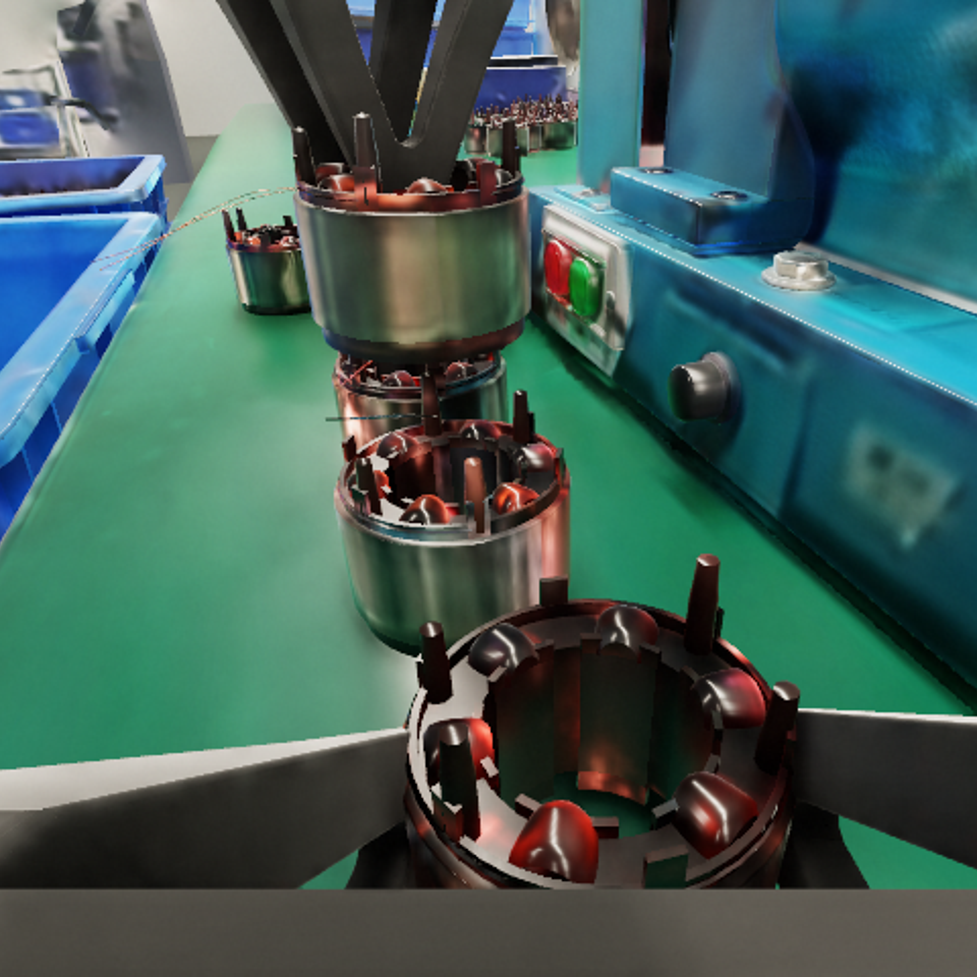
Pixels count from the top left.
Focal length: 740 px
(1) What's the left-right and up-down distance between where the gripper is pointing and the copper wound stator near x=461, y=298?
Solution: Left 2.4 centimetres, up 7.1 centimetres
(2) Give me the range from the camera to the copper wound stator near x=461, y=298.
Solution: 14.7 centimetres
